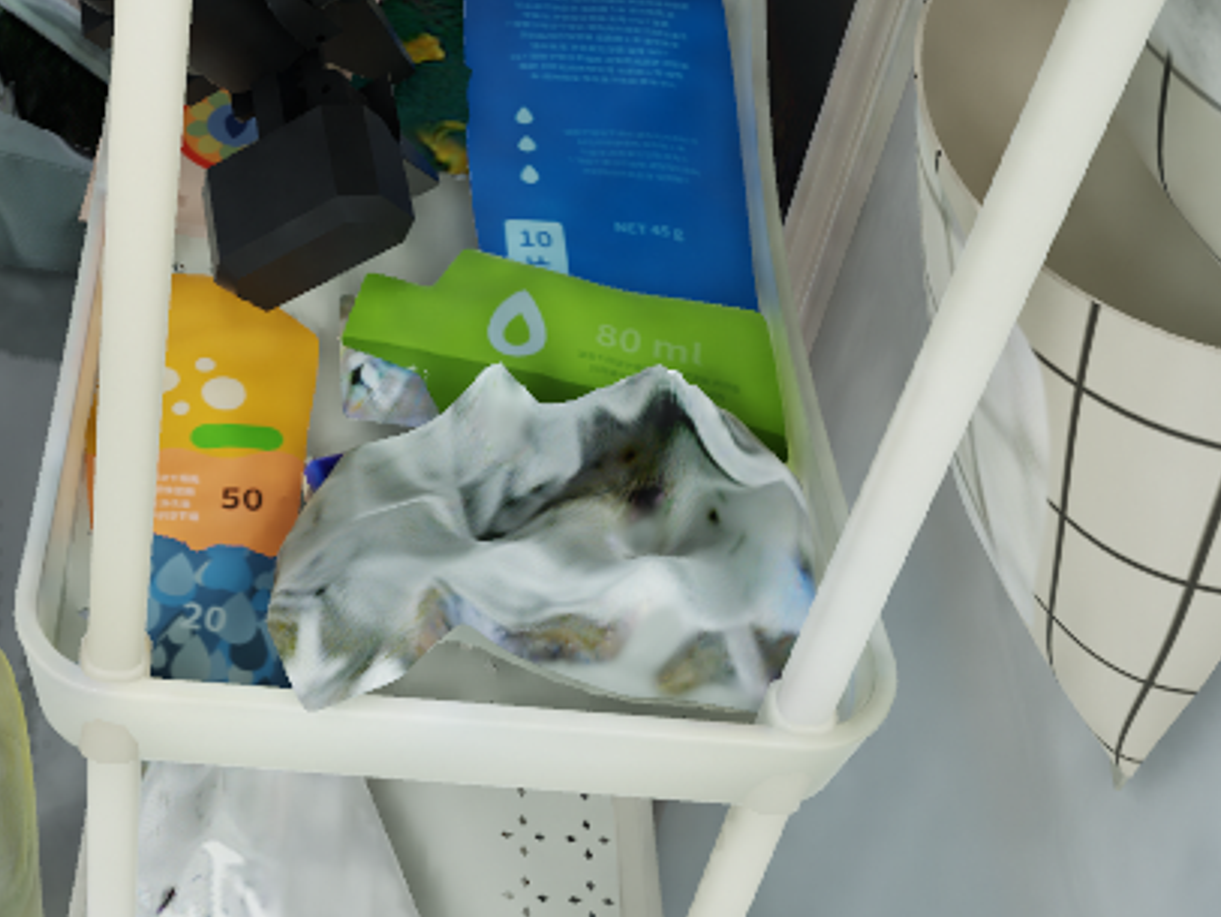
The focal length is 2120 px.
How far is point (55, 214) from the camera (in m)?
1.524
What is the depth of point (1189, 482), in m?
0.484
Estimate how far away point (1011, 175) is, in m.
0.422
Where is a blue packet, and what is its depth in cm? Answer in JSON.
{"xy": [566, 115], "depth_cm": 75.4}
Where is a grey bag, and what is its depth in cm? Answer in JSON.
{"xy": [608, 539], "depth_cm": 60.2}
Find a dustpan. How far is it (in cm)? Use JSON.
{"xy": [28, 226], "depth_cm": 153.4}
